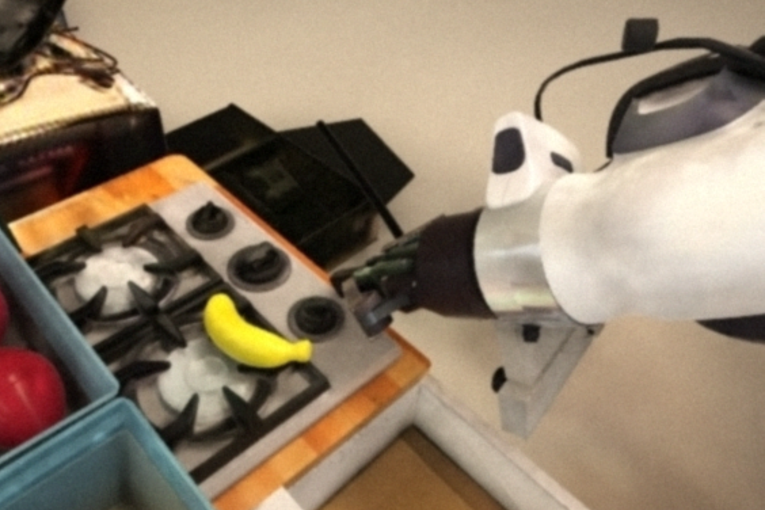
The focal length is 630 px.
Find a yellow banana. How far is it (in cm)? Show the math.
Pixel: (228, 335)
Opposite edges: (205, 312), (291, 360)
Span in the image = sqrt((291 - 205)^2 + (360 - 312)^2) = 98 px
True span: about 7.7 cm
Depth = focal length * true span / span in the image = 630 * 7.7 / 98 = 49.5 cm
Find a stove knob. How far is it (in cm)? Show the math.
Pixel: (214, 223)
Opposite edges: (198, 231), (221, 208)
Span in the image = sqrt((221 - 198)^2 + (231 - 208)^2) = 33 px
True span: about 3.2 cm
Depth = focal length * true span / span in the image = 630 * 3.2 / 33 = 61.1 cm
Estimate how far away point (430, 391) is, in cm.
51.8
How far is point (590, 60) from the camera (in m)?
0.35
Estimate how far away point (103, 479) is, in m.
0.31
